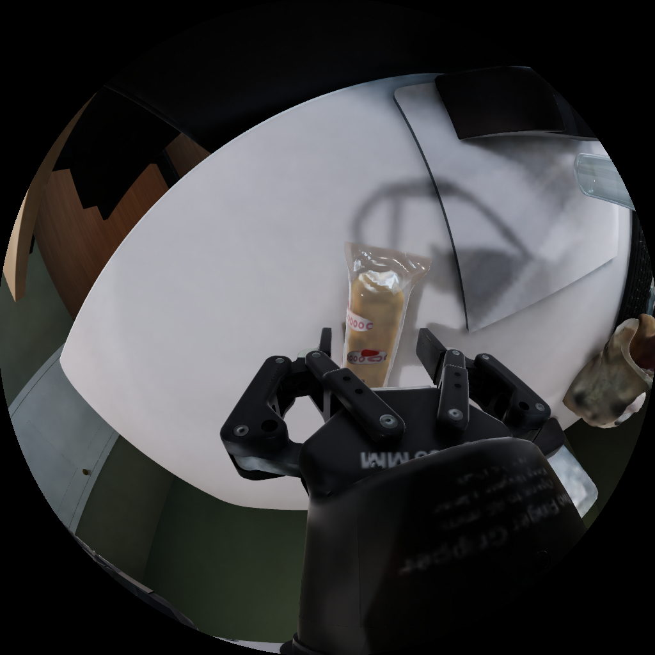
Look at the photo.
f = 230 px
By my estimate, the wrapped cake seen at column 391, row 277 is 129 mm from the camera.
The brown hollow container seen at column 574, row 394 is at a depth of 217 mm.
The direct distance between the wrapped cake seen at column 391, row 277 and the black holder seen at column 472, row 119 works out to 120 mm.
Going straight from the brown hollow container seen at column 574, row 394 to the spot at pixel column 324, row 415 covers 462 mm.
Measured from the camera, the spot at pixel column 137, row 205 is 717 mm away.
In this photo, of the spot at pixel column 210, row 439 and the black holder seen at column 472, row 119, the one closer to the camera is the black holder seen at column 472, row 119.
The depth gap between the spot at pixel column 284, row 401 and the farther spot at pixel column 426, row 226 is 20 mm.
